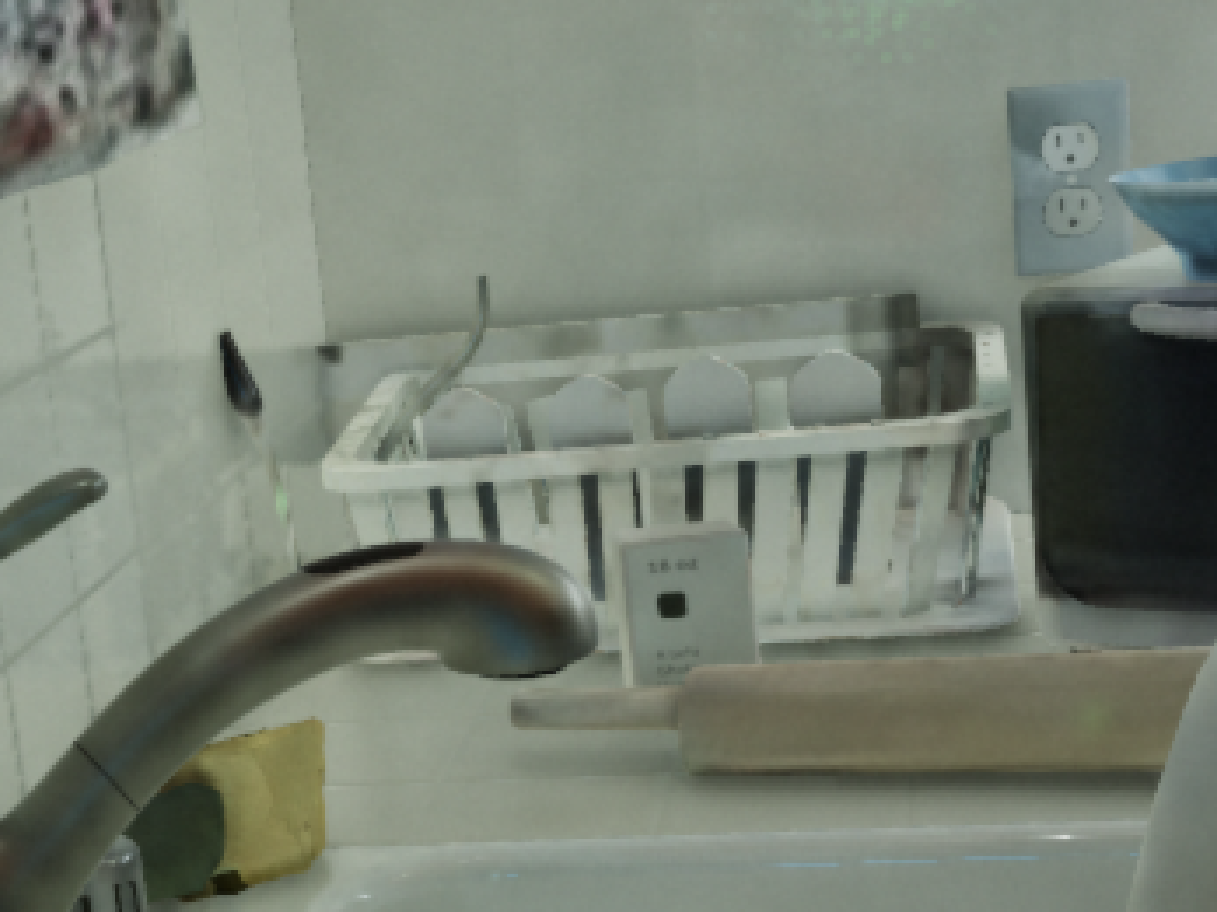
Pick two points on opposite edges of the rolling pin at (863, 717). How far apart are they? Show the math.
Real size: about 5.1 cm
Opposite edges: (861, 661), (865, 771)
Size in pixels = sqrt((865 - 861)^2 + (771 - 661)^2) = 110 px
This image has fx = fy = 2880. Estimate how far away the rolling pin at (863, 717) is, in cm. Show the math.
Depth = focal length * real size / size in pixels = 2880 * 5.1 / 110 = 133.5 cm
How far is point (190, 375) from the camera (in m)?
1.543
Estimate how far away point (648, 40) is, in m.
1.785
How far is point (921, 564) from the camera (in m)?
1.544
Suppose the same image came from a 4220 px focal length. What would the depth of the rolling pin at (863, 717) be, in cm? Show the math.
Depth = focal length * real size / size in pixels = 4220 * 5.1 / 110 = 195.7 cm
